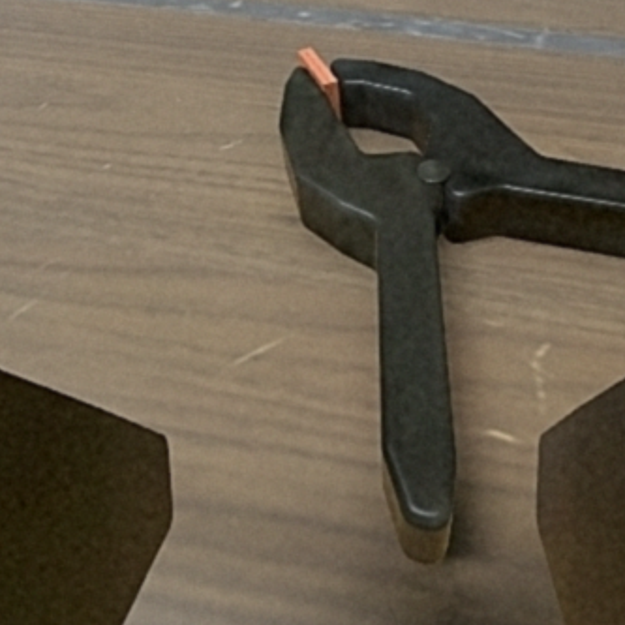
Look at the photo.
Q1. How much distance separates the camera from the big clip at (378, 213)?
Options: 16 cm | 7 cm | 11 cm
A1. 16 cm

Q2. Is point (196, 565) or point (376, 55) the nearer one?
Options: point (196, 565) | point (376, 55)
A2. point (196, 565)

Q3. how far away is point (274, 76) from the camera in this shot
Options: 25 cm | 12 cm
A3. 25 cm

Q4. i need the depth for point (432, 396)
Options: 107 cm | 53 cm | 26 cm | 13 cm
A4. 13 cm

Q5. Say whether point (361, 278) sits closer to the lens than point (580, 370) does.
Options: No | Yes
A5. No

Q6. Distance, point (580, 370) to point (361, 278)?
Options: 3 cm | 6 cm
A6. 6 cm

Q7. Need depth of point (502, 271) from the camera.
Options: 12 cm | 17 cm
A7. 17 cm

